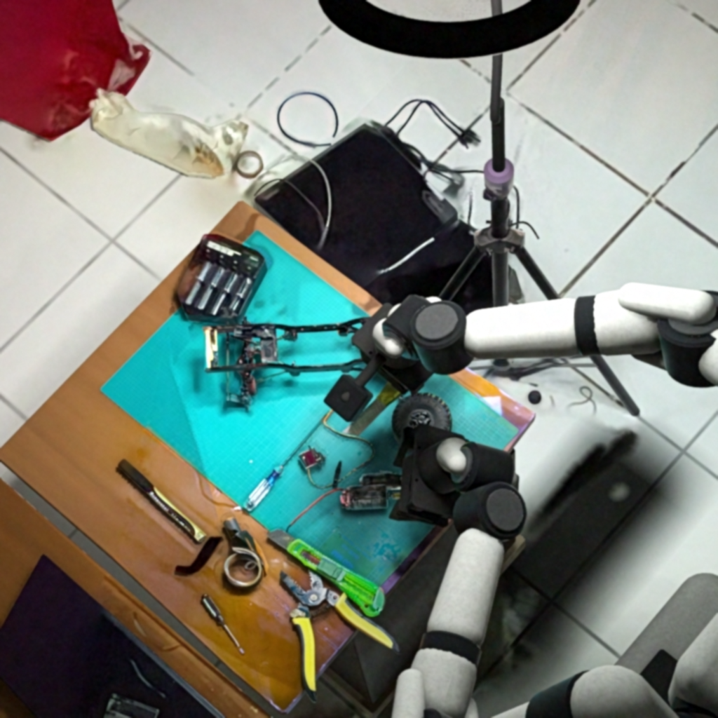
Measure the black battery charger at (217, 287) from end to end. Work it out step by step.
Real span: about 11.4 cm
Edge pixels: (201, 321), (239, 243)
Span in pixels = sqrt((239 - 201)^2 + (321 - 243)^2) = 87 px
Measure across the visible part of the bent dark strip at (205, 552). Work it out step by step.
Real span: about 6.6 cm
Edge pixels: (182, 573), (222, 538)
Span in pixels = sqrt((222 - 182)^2 + (573 - 538)^2) = 53 px
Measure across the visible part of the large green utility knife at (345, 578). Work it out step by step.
Real span: about 15.1 cm
Edge pixels: (288, 533), (382, 608)
Span in pixels = sqrt((382 - 288)^2 + (608 - 533)^2) = 120 px
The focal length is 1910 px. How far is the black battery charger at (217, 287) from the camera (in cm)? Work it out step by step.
Distance = focal length * real span / span in pixels = 1910 * 11.4 / 87 = 250.3 cm
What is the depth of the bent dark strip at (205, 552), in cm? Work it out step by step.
Distance = focal length * real span / span in pixels = 1910 * 6.6 / 53 = 237.8 cm
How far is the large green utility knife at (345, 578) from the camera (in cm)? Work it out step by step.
Distance = focal length * real span / span in pixels = 1910 * 15.1 / 120 = 240.3 cm
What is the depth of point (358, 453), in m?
2.394
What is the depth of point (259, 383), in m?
2.442
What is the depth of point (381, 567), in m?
2.331
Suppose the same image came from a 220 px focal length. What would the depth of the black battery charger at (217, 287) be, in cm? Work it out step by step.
Distance = focal length * real span / span in pixels = 220 * 11.4 / 87 = 28.8 cm
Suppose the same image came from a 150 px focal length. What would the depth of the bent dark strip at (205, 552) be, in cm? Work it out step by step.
Distance = focal length * real span / span in pixels = 150 * 6.6 / 53 = 18.7 cm
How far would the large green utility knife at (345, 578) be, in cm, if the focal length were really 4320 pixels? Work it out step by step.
Distance = focal length * real span / span in pixels = 4320 * 15.1 / 120 = 543.6 cm
